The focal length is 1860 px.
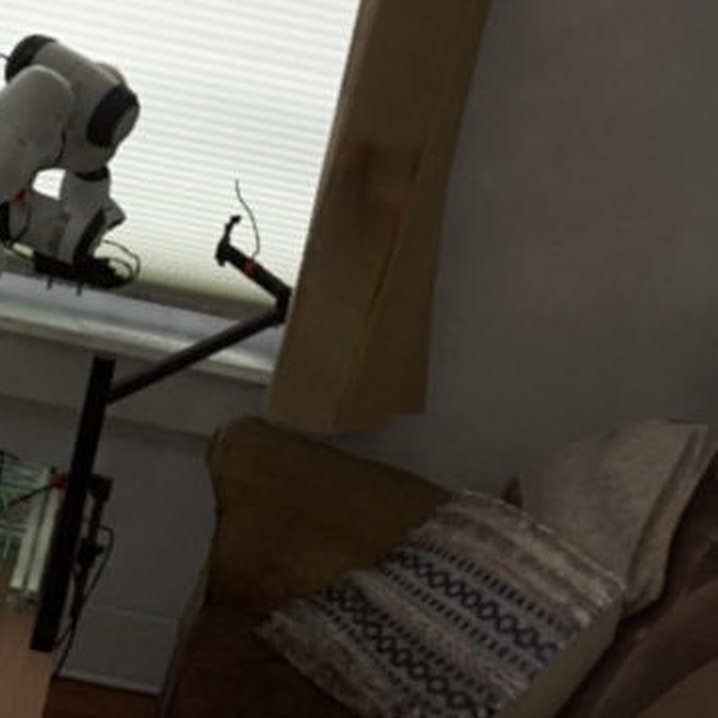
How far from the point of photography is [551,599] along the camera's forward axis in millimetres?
2906

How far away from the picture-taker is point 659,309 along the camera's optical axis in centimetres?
362.3

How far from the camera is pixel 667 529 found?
3.00 metres

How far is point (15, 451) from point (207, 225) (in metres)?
0.63

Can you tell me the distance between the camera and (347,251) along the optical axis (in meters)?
3.24

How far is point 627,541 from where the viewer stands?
299.9 centimetres

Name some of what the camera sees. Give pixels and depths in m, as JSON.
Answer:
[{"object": "patterned pillow", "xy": [457, 689], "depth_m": 2.885}]

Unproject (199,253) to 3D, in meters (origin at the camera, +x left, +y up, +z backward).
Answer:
(0.295, 0.195, -3.420)

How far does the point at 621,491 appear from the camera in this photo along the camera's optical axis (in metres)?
3.08

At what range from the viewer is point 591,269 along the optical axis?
11.767ft

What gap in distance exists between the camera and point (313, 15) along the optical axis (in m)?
3.28

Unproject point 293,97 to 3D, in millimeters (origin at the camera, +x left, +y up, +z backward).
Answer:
(119, 470, -3336)

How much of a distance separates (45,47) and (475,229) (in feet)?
3.48
